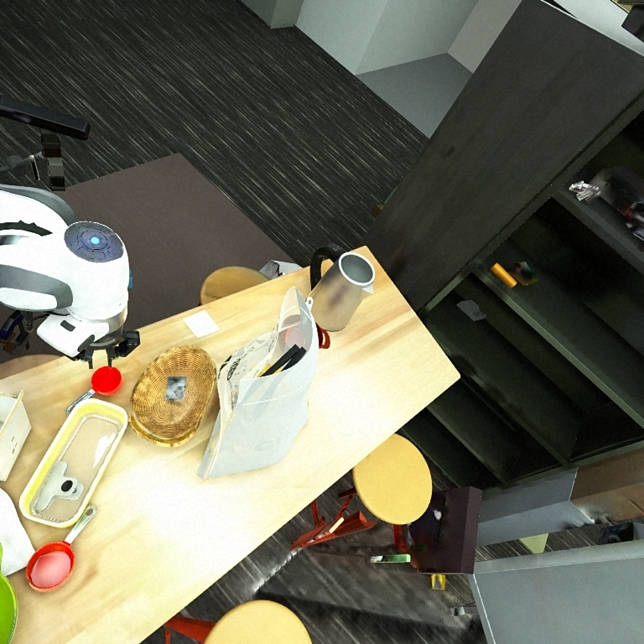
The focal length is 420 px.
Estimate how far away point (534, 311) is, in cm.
155.9
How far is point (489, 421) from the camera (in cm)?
218.1
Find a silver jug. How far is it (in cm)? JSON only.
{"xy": [348, 267], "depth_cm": 117.2}
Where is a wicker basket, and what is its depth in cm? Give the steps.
Pixel: (194, 418)
Edges: (150, 435), (195, 346)
Apparent size = √((195 − 150)² + (435 − 346)²) = 100 px
Real size ≈ 22.6 cm
Distance = focal length × real size / apparent size = 420 × 22.6 / 100 = 94.9 cm
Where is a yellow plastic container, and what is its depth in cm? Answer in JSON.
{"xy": [82, 432], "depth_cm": 90.6}
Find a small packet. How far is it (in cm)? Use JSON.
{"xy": [173, 386], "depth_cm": 99.9}
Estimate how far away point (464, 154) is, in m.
1.387
